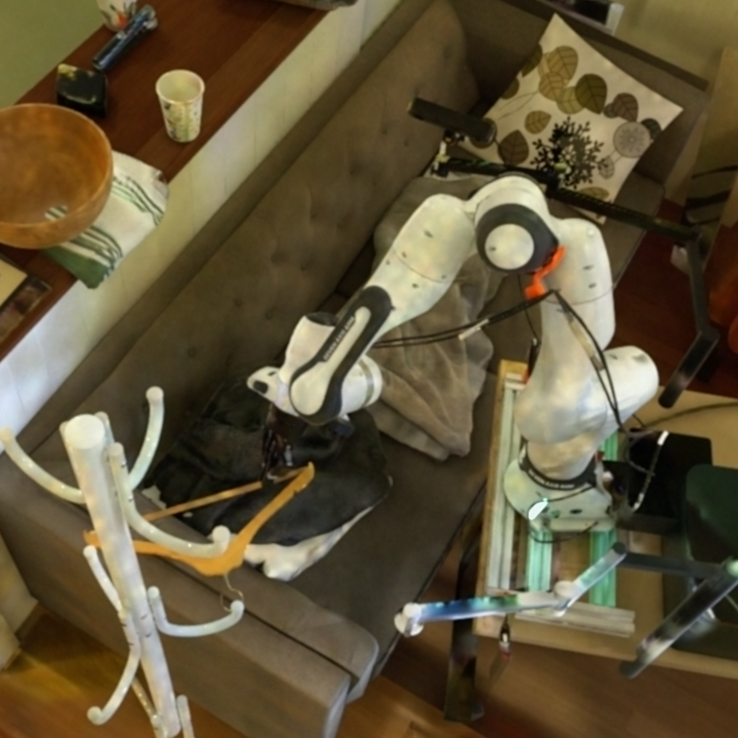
Pick the farther one: point [503, 115] or the wooden bowl at [6, 188].
point [503, 115]
Measure the straight-line distance from point [156, 423] to the wooden bowl at [6, 188]. I need it in feet. A rough figure will do. Just the number.
3
Depth reading at the white coat stand at [106, 510]? I need it in feet. A rough figure will do. Just the number.
4
Which is further into the scene, point [156, 423] or point [658, 551]?
point [658, 551]
what's the real distance the white coat stand at [106, 510] to point [658, 551]
I need it in feet. A rough figure will do. Just the number.
4
Give the depth of point [401, 170] relative to the camera. I need it in feet. A rough figure will do. Just the number.
9
Estimate the camera's range to point [191, 360]. I need it in feet. A rough figure will do. Just the number.
7
